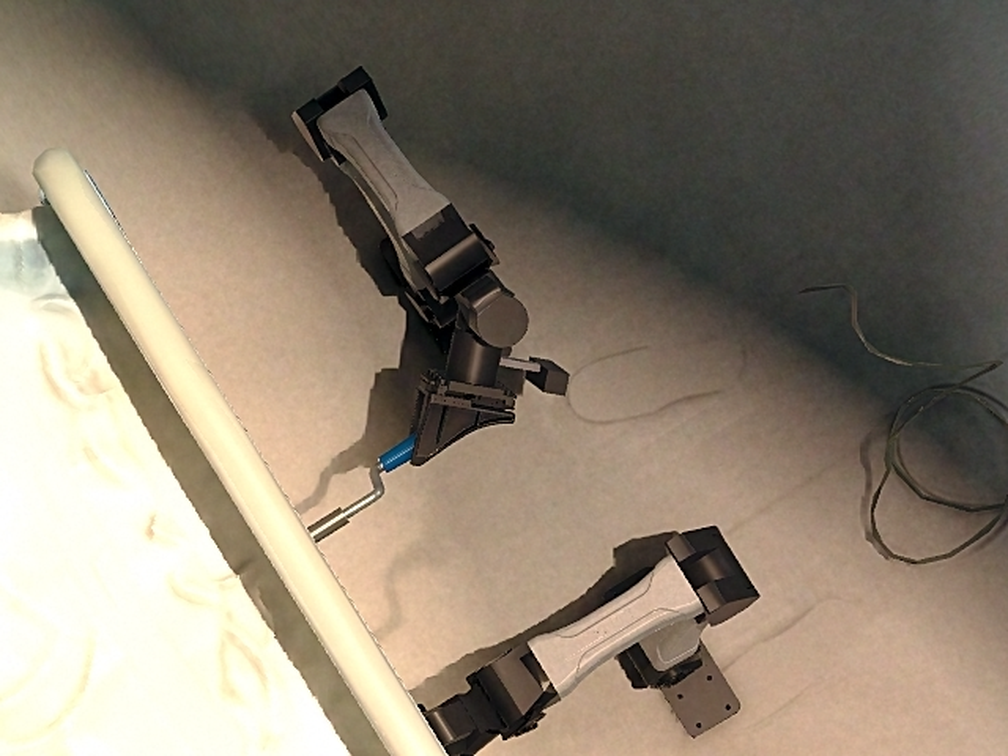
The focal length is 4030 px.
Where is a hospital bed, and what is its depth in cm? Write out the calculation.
Location: (210, 410)
Edges: (215, 471), (256, 446)
Size in pixels = sqrt((256 - 215)^2 + (471 - 446)^2) = 48 px
Actual size: about 4.7 cm
Distance from the camera = focal length * actual size / size in pixels = 4030 * 4.7 / 48 = 394.6 cm
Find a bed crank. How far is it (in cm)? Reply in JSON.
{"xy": [329, 523], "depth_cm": 432.1}
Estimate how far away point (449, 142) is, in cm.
485.0
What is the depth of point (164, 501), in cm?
413.0
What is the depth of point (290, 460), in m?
4.776
